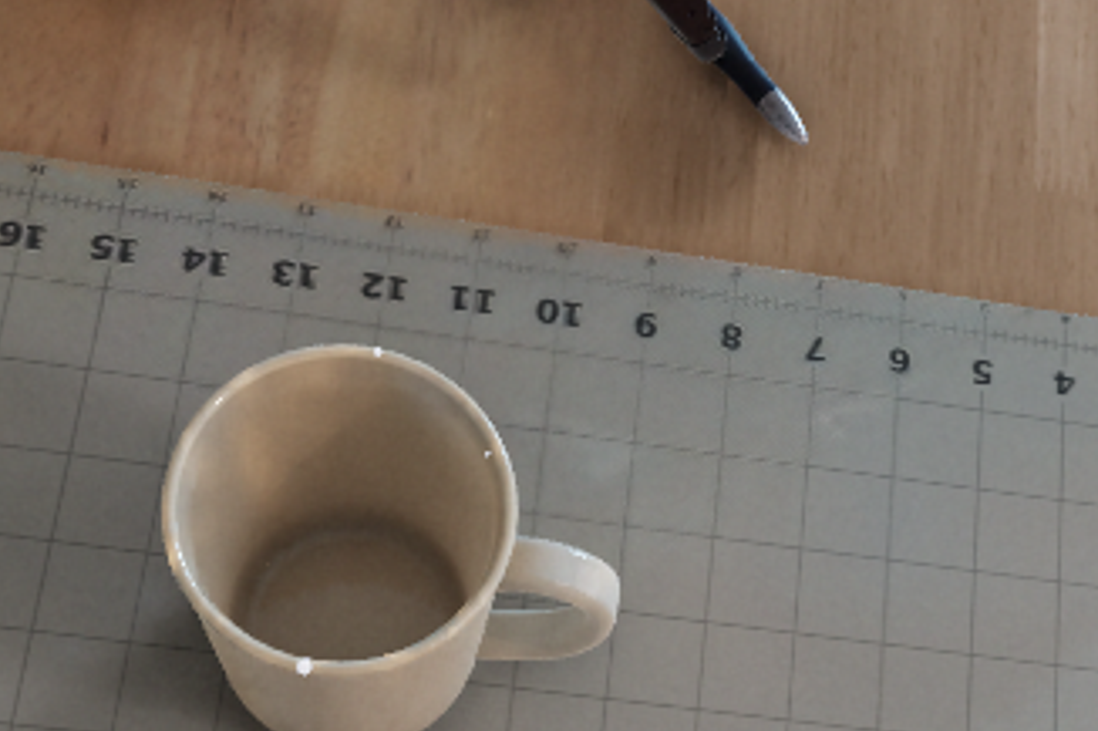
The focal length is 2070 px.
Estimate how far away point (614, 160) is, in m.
0.627
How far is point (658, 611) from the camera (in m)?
0.577
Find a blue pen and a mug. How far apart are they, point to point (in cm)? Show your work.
Blue pen: at (786, 116), depth: about 63.0 cm
Mug: at (368, 638), depth: about 55.4 cm
Gap in the image plane: about 19.1 cm
Depth gap = 63.0 - 55.4 = 7.6 cm
Total distance = sqrt(gap in the image plane^2 + depth gap^2) = sqrt(19.1^2 + 7.6^2) = 20.6 cm
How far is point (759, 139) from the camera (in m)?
0.638
